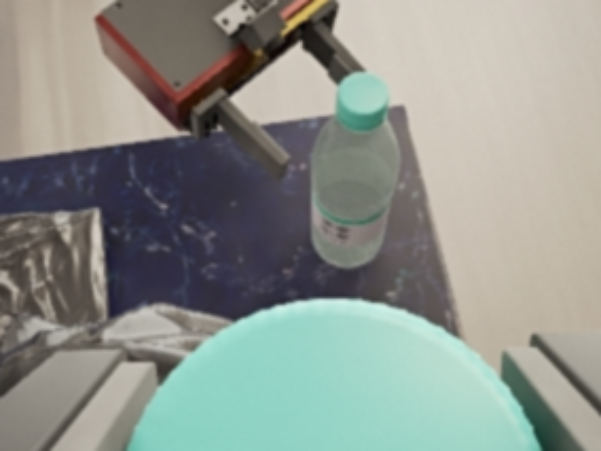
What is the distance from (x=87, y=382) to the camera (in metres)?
0.053

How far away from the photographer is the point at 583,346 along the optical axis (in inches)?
2.20

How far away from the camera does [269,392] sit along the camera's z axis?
4.7cm

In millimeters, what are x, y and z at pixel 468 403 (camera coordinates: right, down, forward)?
(12, 13, 46)

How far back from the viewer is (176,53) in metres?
0.469

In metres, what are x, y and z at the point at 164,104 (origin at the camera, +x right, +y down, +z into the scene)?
(-0.095, -0.081, 0.479)

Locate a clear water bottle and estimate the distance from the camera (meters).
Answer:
(360, 200), 0.469 meters

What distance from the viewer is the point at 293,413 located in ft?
0.153

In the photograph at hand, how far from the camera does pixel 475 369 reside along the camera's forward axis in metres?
0.048

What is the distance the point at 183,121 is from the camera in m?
0.485

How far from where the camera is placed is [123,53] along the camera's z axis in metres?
0.471
